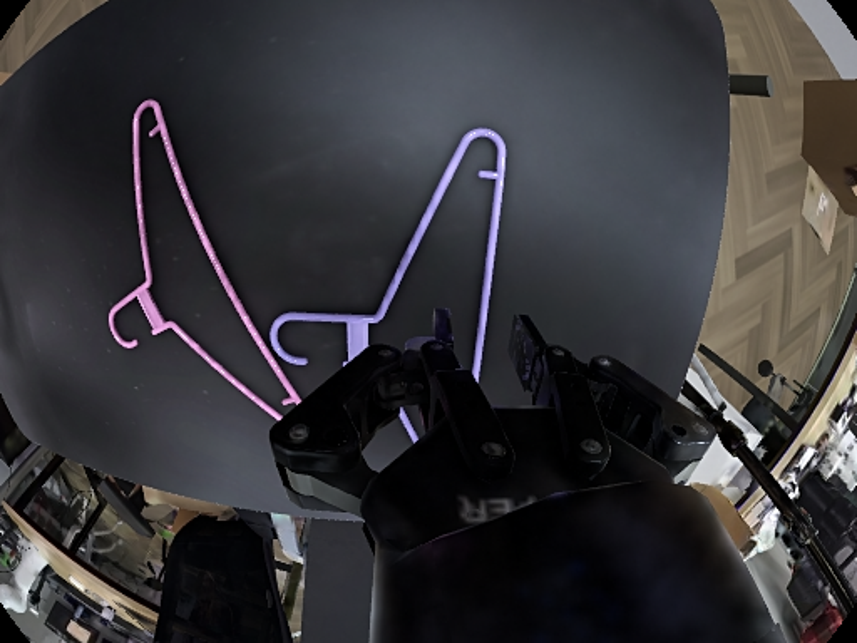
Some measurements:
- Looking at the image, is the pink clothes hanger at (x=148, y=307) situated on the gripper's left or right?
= left
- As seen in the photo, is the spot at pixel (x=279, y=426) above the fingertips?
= no
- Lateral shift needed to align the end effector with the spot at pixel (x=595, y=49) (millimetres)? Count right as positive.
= +123
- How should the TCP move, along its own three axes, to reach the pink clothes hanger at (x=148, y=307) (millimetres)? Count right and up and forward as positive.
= [-326, -32, +120]
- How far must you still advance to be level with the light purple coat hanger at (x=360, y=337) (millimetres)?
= 124
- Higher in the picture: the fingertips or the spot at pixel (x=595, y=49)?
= the spot at pixel (x=595, y=49)
